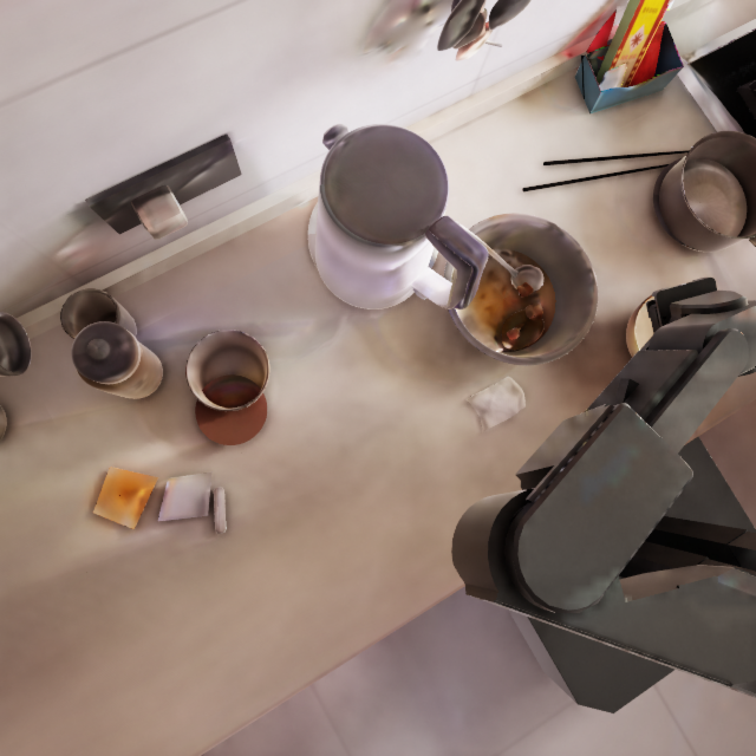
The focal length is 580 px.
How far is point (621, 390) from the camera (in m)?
0.517
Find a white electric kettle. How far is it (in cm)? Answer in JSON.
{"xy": [367, 225], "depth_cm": 59.1}
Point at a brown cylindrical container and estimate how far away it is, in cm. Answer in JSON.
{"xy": [105, 341], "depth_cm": 63.3}
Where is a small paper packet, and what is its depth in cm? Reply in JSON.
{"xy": [193, 502], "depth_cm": 76.6}
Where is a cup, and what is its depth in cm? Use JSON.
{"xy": [228, 383], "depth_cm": 79.0}
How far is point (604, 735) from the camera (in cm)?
157.9
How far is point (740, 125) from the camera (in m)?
0.931
